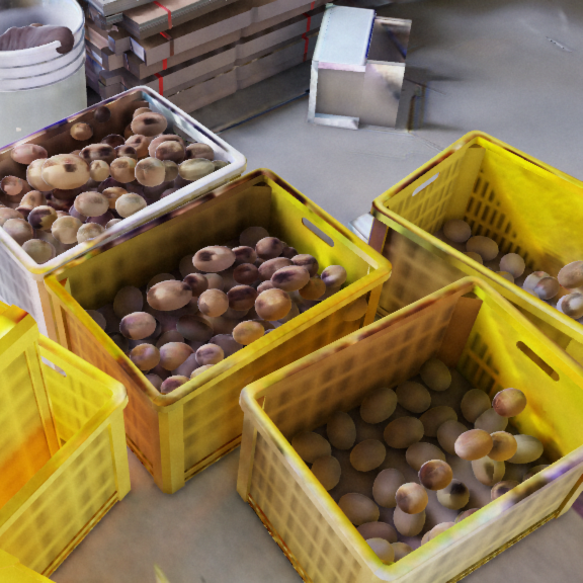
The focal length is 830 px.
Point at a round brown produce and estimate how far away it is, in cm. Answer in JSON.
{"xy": [281, 303], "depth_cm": 137.4}
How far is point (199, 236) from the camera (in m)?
1.575
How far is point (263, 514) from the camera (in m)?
1.377
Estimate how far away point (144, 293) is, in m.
1.545
